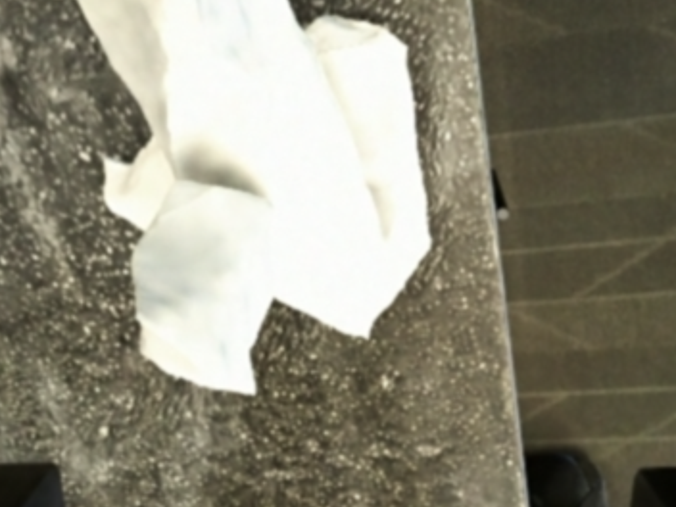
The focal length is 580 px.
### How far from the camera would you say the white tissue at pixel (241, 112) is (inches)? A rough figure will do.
6

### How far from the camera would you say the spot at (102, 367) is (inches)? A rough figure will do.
12

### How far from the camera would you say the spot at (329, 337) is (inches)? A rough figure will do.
11

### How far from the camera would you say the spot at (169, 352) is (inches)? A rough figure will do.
5

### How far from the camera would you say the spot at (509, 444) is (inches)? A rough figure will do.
11

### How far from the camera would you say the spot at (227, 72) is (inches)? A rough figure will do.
5

